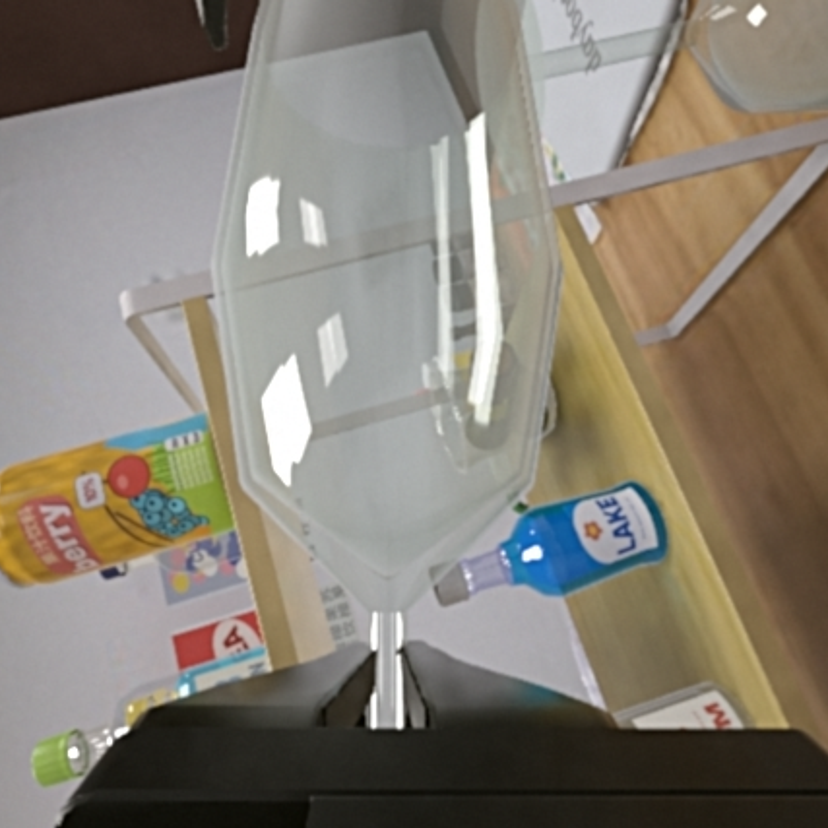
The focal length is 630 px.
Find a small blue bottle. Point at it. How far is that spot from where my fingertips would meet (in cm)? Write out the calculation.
Where the fingertips would meet: pixel (390, 668), depth: about 13.7 cm
Small blue bottle: pixel (532, 559), depth: about 26.9 cm
Ahead = object depth - fingertip depth = 26.9 - 13.7 = 13.2 cm
Right of the fingertips: about 5.7 cm
Down from the fingertips: about -0.4 cm
Straight-line distance = sqrt(ahead^2 + right^2 + down^2) = sqrt(13.2^2 + 5.7^2 + (-0.4)^2) = 14.4 cm
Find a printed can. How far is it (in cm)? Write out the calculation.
Pixel: (59, 497)
Edge pixels: (83, 444), (116, 564)
Size in pixels = sqrt((116 - 83)^2 + (564 - 444)^2) = 124 px
Actual size: about 5.5 cm
Depth = focal length * actual size / size in pixels = 630 * 5.5 / 124 = 27.9 cm
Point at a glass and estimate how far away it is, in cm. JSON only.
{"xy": [365, 388], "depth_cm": 10.3}
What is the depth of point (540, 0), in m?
0.547
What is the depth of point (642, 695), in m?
0.356
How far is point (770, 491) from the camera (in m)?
0.460
